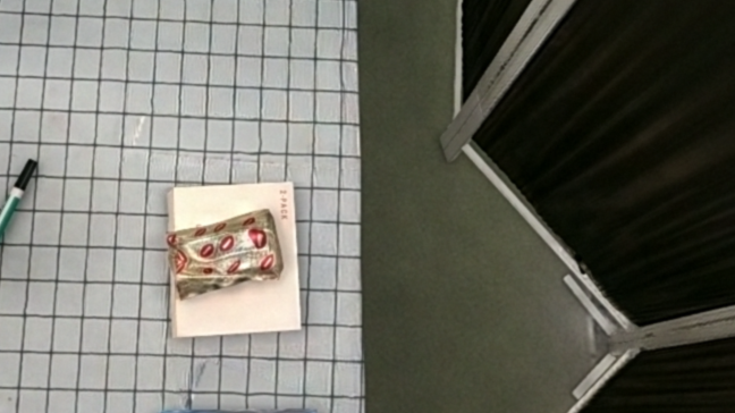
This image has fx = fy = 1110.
Prompt: In the real world, how wide is the foil bag @ (256, 235)? In m, please. Format: JSON
Response: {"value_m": 0.1}

Prompt: What's the depth of the foil bag @ (256, 235) in this frame? In m, please. Format: JSON
Response: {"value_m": 1.5}

